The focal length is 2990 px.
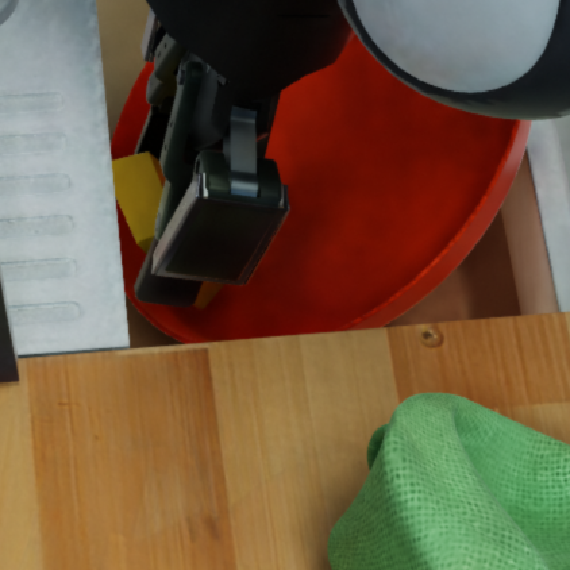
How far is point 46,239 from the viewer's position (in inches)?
39.91

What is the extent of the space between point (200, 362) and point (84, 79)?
129 millimetres

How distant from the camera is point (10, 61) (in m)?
1.061

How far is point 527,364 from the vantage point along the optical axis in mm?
988

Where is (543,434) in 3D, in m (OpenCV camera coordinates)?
(0.082, 0.047, 0.951)

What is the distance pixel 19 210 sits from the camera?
1021 millimetres

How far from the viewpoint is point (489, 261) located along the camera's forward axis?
3.654 ft

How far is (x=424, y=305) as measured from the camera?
1.107m

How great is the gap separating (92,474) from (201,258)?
0.343 feet

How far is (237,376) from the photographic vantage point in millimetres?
982

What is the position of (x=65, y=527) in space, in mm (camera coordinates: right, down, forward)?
(-69, 76, 945)

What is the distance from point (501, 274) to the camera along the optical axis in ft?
3.640

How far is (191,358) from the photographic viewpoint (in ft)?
3.233

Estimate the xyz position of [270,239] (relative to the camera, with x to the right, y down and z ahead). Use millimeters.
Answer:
(-5, -15, 1020)
